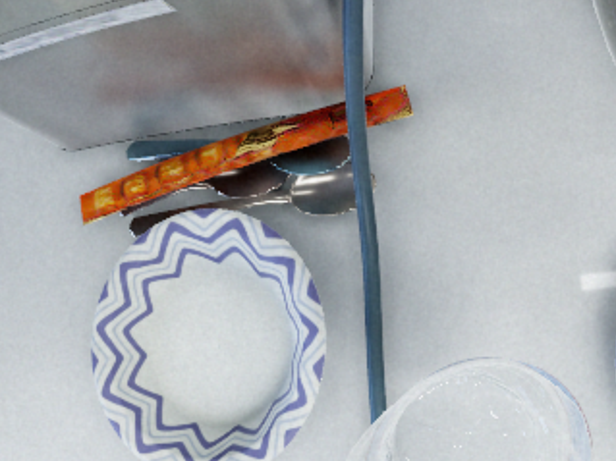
the spot at (460, 247) z-depth (inches)	14.6
closer to viewer the spot at (273, 390) vs the clear plastic water bottle located at (508, 425)	clear plastic water bottle located at (508, 425)
shallower of the spot at (184, 6) and the spot at (253, 427)	spot at (184, 6)
depth at the spot at (172, 33) (inches)	11.5
depth to the spot at (423, 313) (inches)	14.6
estimated depth of the spot at (313, 108) (inches)	15.7
the clear plastic water bottle located at (508, 425) / the spot at (313, 108) distance (inches)	11.7
